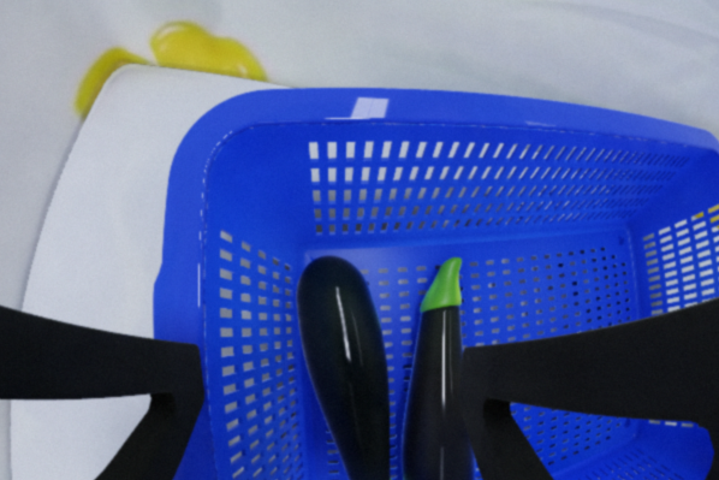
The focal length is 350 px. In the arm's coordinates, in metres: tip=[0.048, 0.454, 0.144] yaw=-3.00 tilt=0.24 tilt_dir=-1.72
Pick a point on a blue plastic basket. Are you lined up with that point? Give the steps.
Blue plastic basket: at (265, 202)
Spot straight below the gripper: (324, 337)
Offset right in the picture ≈ -0.028 m
Offset up in the picture ≈ 0.064 m
Picture right, in the arm's axes = (cos(yaw), sin(yaw)) = (cos(-3.00), sin(-3.00)) = (-0.990, -0.141)
Picture up, in the arm's axes = (-sin(yaw), cos(yaw)) = (0.141, -0.990)
Move = offset right · picture right + offset up · picture up = -0.028 · (-0.990, -0.141) + 0.064 · (0.141, -0.990) = (0.037, -0.059) m
Target = tip + move = (0.048, 0.454) + (0.037, -0.059) = (0.085, 0.395) m
Length of the move = √(0.037² + (-0.059)²) = 0.070 m
Lined up (within 0.02 m)? 0.070 ≥ 0.02, so no
